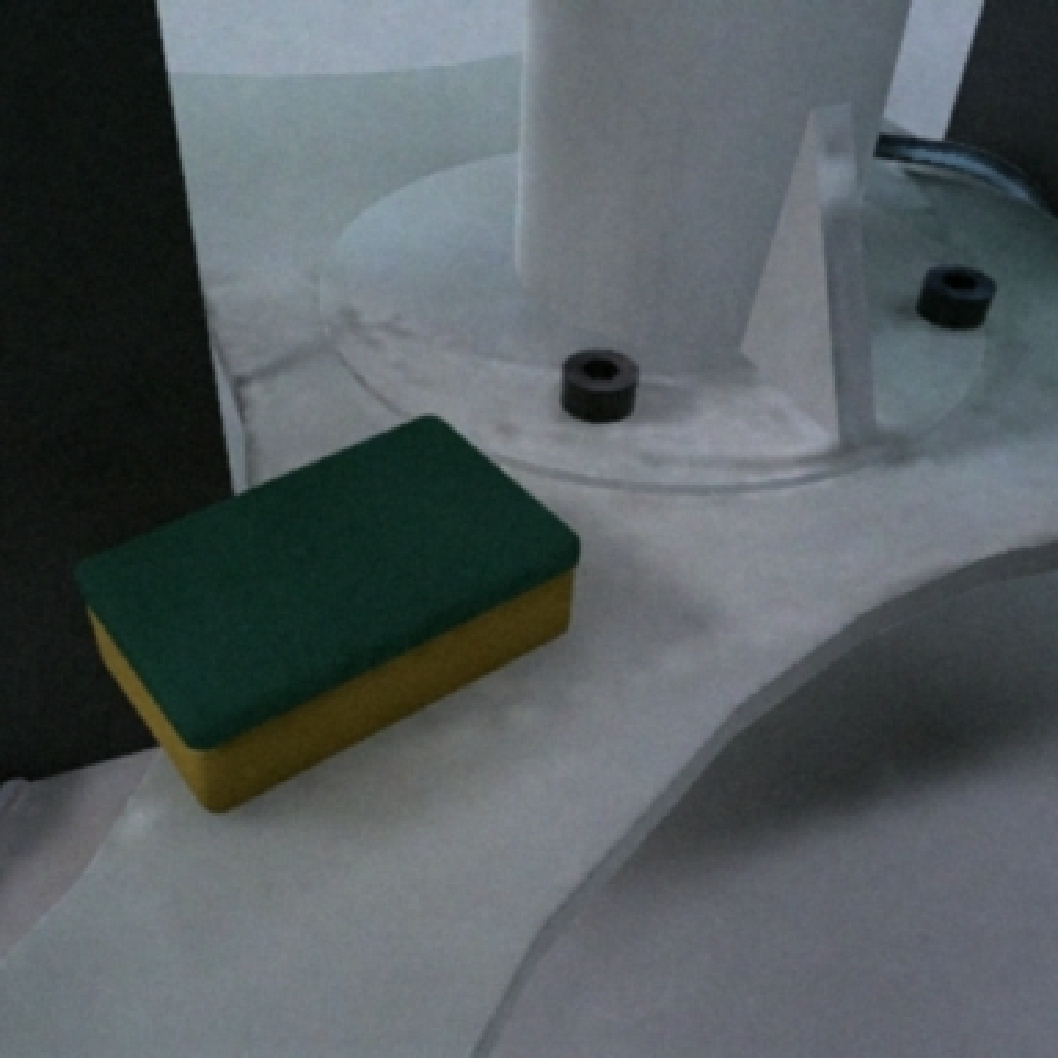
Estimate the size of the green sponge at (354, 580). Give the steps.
Actual size ≈ 10.5 cm
Edges: (130, 699), (525, 490)
Apparent size = √((525 − 130)² + (699 − 490)²) = 447 px
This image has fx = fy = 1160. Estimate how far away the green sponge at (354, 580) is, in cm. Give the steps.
Depth = focal length × actual size ÷ apparent size = 1160 × 10.5 ÷ 447 = 27.2 cm
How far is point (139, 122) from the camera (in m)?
0.259
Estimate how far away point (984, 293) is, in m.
0.395
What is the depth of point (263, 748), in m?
0.247
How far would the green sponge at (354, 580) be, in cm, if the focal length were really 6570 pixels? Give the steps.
Depth = focal length × actual size ÷ apparent size = 6570 × 10.5 ÷ 447 = 154.3 cm
